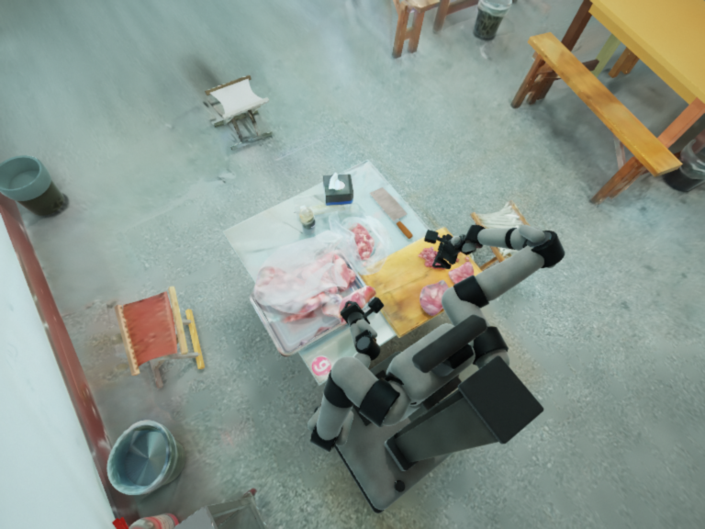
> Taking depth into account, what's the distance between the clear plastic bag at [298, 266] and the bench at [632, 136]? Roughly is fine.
Approx. 2.0 m
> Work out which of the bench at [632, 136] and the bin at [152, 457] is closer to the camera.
The bin
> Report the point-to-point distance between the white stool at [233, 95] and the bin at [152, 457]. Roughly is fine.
Approx. 2.0 m
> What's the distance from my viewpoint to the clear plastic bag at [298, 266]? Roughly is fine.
Approx. 1.6 m
